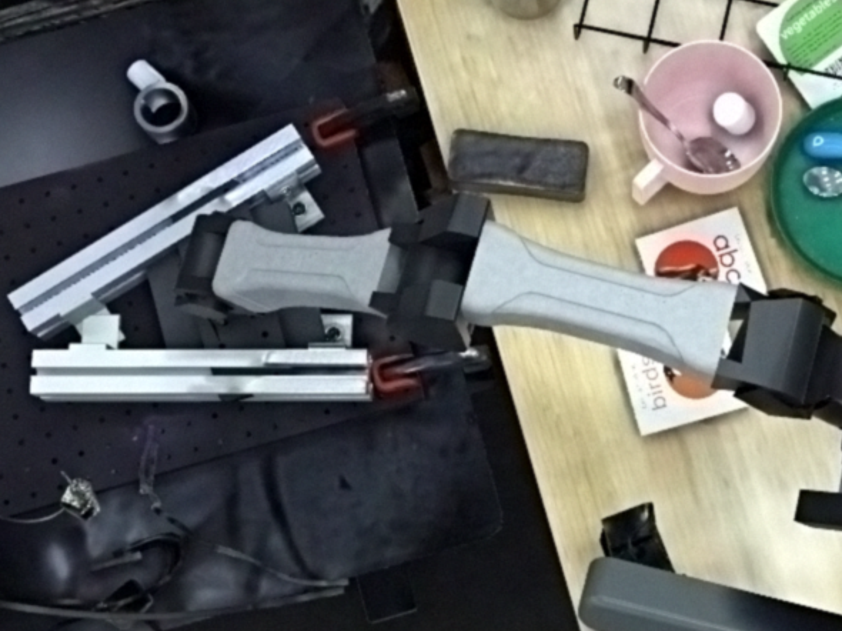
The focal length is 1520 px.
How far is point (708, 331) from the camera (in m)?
1.029
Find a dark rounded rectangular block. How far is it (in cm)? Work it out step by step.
Location: (475, 157)
Edges: (448, 158), (589, 173)
Size in pixels = √((589 - 448)² + (173 - 158)²) = 142 px
Real size ≈ 12.9 cm
Distance from the camera = focal length · real size / size in pixels = 1520 · 12.9 / 142 = 138.1 cm
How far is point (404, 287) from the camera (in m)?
1.098
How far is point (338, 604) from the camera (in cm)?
209.7
